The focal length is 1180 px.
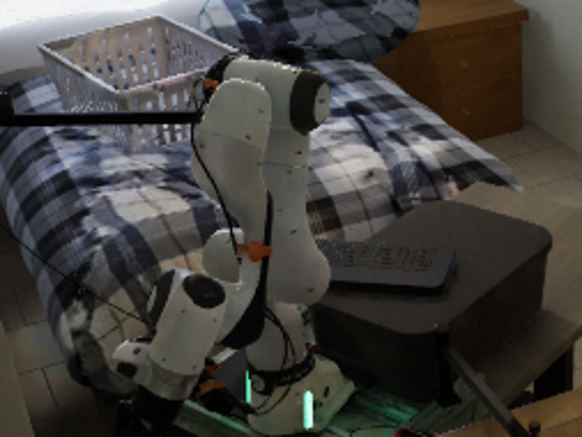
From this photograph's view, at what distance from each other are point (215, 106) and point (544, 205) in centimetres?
140.9

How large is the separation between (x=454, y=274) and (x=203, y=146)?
0.75 meters

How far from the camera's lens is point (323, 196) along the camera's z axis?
3344mm

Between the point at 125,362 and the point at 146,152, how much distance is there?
1.92 meters

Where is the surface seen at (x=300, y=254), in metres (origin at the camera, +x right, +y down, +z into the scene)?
(0.017, 0.062, 2.083)

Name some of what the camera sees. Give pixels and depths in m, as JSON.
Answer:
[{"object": "keyboard", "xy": [371, 267], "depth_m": 2.450}, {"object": "laundry basket", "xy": [185, 77], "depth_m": 3.616}]

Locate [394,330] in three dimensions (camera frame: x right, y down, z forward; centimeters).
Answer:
(19.9, 21.6, 227.6)

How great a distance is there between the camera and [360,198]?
335.9cm

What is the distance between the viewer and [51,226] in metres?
3.50

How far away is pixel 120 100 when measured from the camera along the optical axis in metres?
3.54

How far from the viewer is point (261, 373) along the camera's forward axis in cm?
221.7

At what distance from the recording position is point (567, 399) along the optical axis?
212.8 cm

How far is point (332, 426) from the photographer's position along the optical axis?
2.28 metres

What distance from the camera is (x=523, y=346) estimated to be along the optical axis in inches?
98.73
